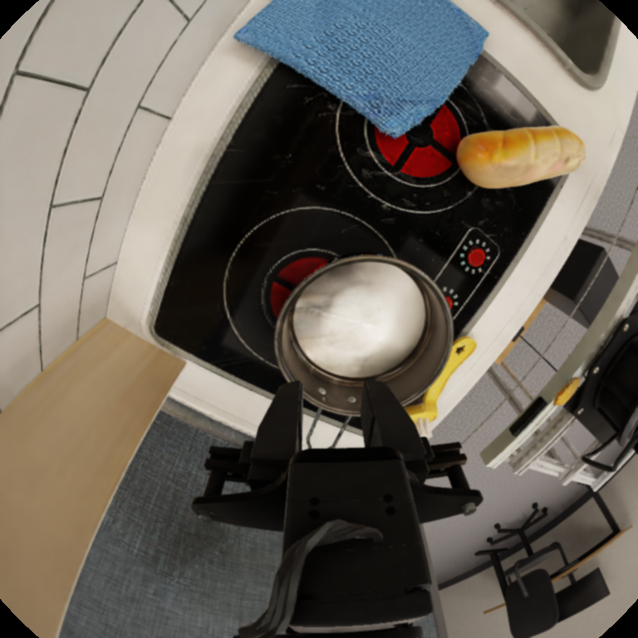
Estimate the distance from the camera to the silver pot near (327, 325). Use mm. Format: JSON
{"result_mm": 177}

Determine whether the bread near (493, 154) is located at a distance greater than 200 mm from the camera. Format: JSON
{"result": false}

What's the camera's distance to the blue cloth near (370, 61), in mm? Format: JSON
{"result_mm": 110}

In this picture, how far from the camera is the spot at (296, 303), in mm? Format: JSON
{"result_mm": 171}

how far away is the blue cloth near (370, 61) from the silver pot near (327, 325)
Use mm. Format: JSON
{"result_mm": 156}

